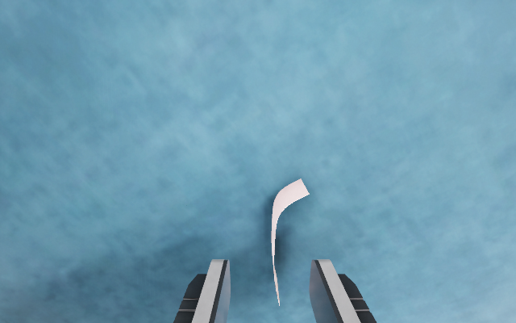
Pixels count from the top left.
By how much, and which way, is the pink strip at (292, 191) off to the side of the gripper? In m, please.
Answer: right 0.011m
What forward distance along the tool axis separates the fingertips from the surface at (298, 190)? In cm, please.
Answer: 2.3cm
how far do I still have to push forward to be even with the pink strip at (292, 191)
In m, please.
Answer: 0.026m
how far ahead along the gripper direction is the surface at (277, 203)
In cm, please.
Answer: 2.6cm
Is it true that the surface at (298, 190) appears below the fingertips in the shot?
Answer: no
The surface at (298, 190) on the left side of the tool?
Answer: no
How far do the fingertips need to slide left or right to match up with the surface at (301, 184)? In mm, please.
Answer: right 16mm
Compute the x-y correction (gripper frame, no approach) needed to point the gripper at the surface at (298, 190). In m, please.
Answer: right 0.014m, then up 0.032m
